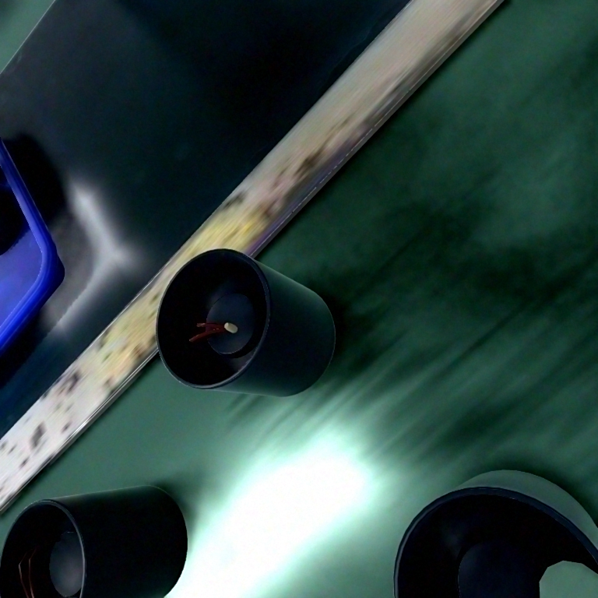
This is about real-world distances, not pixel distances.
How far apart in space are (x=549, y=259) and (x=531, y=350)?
0.042 meters

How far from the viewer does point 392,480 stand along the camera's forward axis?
228 mm

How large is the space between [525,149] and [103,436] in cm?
30.2

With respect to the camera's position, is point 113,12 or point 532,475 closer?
point 532,475

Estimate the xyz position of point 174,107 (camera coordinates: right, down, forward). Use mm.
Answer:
(-91, -140, 356)

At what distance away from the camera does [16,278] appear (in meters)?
0.395

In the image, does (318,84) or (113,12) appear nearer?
(318,84)

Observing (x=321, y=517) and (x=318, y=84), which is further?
(x=318, y=84)

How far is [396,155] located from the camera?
26.5cm

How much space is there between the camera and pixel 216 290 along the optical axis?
24.0 centimetres

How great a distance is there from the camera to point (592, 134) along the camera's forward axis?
22.1 centimetres

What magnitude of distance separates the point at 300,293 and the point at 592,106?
6.31 inches

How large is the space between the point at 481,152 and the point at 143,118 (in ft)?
0.833

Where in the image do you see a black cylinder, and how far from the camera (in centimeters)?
[260,333], 22.0 centimeters

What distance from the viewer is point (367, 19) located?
29.0 centimetres

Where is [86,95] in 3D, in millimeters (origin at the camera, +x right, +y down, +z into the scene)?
(-181, -174, 413)

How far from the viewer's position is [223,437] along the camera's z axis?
0.277 meters

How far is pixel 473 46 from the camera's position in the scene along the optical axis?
0.258 m
